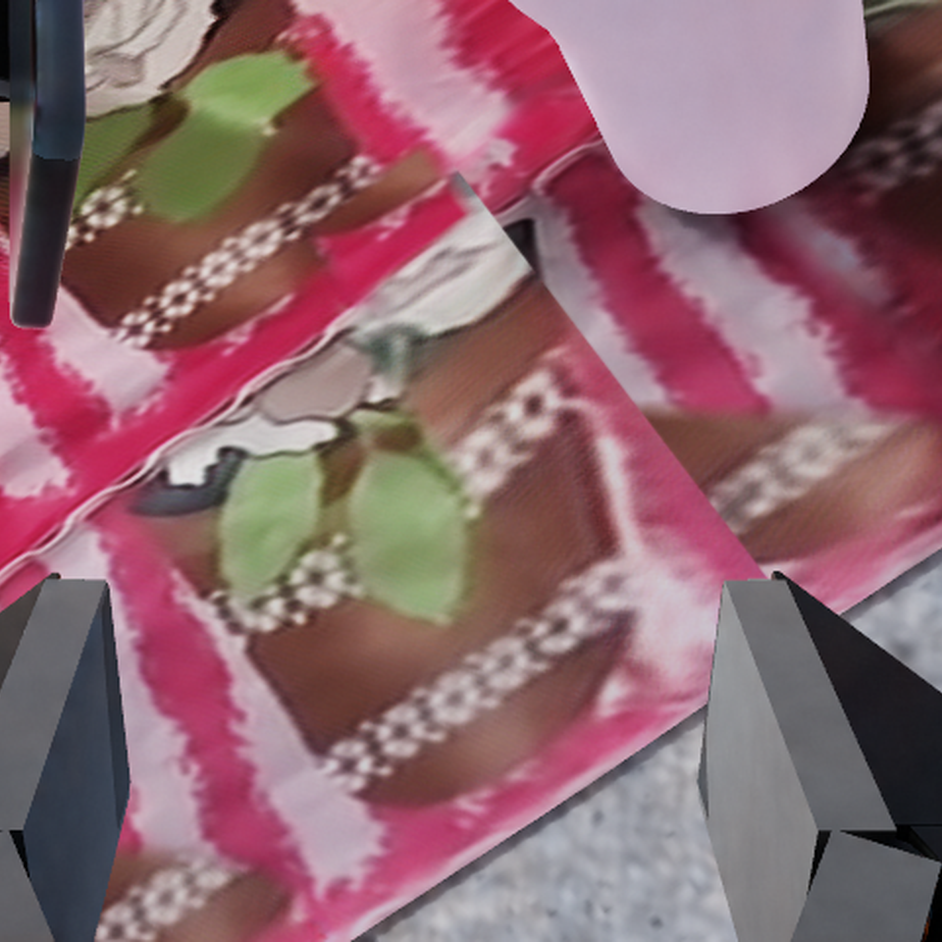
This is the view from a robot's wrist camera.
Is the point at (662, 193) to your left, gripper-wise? no
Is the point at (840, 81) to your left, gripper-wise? no
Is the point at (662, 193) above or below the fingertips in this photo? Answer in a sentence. The point at (662, 193) appears above the fingertips in the photo.
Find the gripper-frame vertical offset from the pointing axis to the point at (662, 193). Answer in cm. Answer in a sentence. The TCP, moving up or down in the gripper's frame to center on the point at (662, 193), needs to go 2.0 centimeters down.
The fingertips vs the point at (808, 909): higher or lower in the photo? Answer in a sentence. In the photo, the fingertips appear higher than the point at (808, 909).
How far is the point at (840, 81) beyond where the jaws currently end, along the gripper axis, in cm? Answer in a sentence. The approach-axis offset between the TCP and the point at (840, 81) is 21.5 centimeters.
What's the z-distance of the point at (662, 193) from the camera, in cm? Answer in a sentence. The point at (662, 193) appears at a camera distance of 37.0 centimeters.
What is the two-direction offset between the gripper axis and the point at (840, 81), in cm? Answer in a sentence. The sideways and vertical offset from the gripper's axis to the point at (840, 81) is 10.1 centimeters to the right and 1.3 centimeters up.
